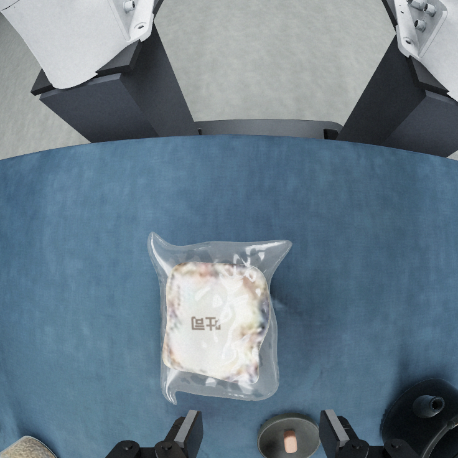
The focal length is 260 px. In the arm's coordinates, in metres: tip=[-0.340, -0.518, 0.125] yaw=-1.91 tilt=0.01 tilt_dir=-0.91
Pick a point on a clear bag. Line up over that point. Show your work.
Clear bag: at (213, 313)
Spot straight below the gripper: (260, 392)
Gap right in the image: about -0.034 m
Gap up in the image: about 0.066 m
Image right, in the arm's axes = (cos(yaw), sin(yaw)) = (cos(-1.91), sin(-1.91)) = (-0.333, -0.943)
Image up, in the arm's axes = (-sin(yaw), cos(yaw)) = (0.943, -0.333)
Move = gap right * image right + gap up * image up = -0.034 * (-0.333, -0.943) + 0.066 * (0.943, -0.333) = (0.074, 0.010) m
Goal = tip + move = (-0.340, -0.518) + (0.074, 0.010) = (-0.266, -0.508) m
Length of the move = sqrt(0.074^2 + 0.010^2) = 0.075 m
Lined up before moving (within 0.02 m)? 0.075 >= 0.02, so no
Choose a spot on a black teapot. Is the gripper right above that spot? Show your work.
Black teapot: at (434, 402)
Spot straight below the gripper: (260, 392)
Gap right in the image: about 0.135 m
Gap up in the image: about -0.013 m
Image right, in the arm's axes = (cos(yaw), sin(yaw)) = (cos(-1.91), sin(-1.91)) = (-0.333, -0.943)
Image up, in the arm's axes = (-sin(yaw), cos(yaw)) = (0.943, -0.333)
Move = gap right * image right + gap up * image up = 0.135 * (-0.333, -0.943) + (-0.013) * (0.943, -0.333) = (-0.057, -0.123) m
Goal = tip + move = (-0.340, -0.518) + (-0.057, -0.123) = (-0.397, -0.641) m
Length of the move = sqrt((-0.057)^2 + (-0.123)^2) = 0.136 m
Lined up (within 0.02 m)? 0.136 >= 0.02, so no
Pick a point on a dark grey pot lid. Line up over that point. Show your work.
Dark grey pot lid: at (290, 439)
Spot straight below the gripper: (260, 392)
Gap right in the image: about 0.026 m
Gap up in the image: about -0.052 m
Image right, in the arm's axes = (cos(yaw), sin(yaw)) = (cos(-1.91), sin(-1.91)) = (-0.333, -0.943)
Image up, in the arm's axes = (-sin(yaw), cos(yaw)) = (0.943, -0.333)
Move = gap right * image right + gap up * image up = 0.026 * (-0.333, -0.943) + (-0.052) * (0.943, -0.333) = (-0.058, -0.007) m
Goal = tip + move = (-0.340, -0.518) + (-0.058, -0.007) = (-0.398, -0.525) m
Length of the move = sqrt((-0.058)^2 + (-0.007)^2) = 0.058 m
Lined up before moving (within 0.02 m)? 0.058 >= 0.02, so no
